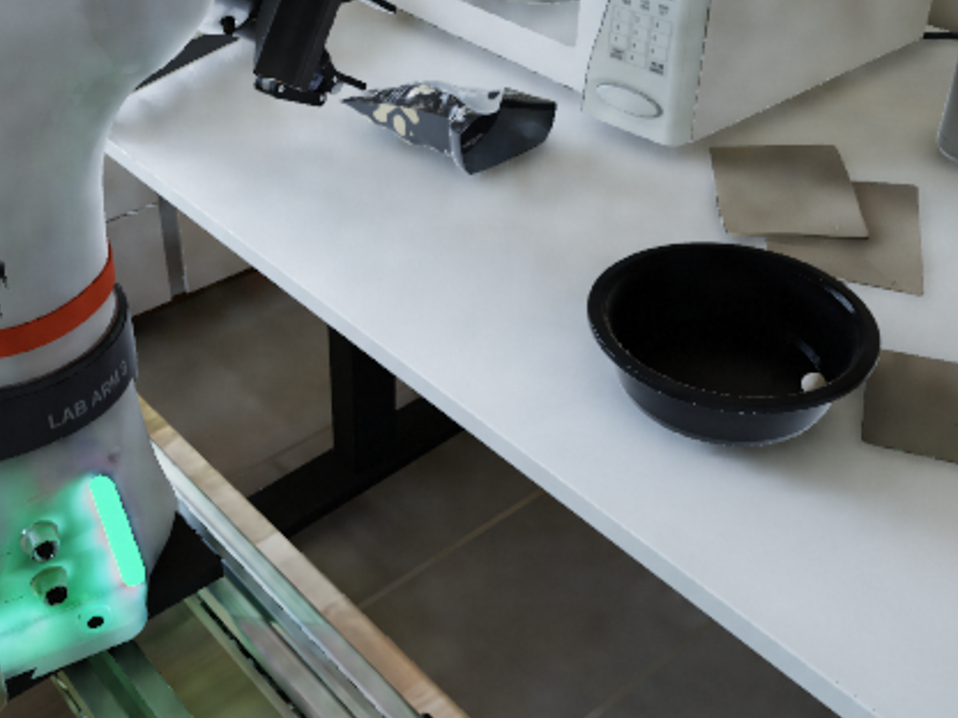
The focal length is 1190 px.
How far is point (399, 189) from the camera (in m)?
1.026
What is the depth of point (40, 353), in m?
0.523
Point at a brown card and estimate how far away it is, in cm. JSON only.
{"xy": [938, 403], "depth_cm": 76.0}
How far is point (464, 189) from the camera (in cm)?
102.1
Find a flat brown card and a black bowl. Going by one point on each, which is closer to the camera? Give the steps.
Flat brown card: pixel (807, 199), depth ≈ 97.0 cm
Black bowl: pixel (756, 346), depth ≈ 81.6 cm
Comparison: 81.6 < 97.0
Answer: black bowl
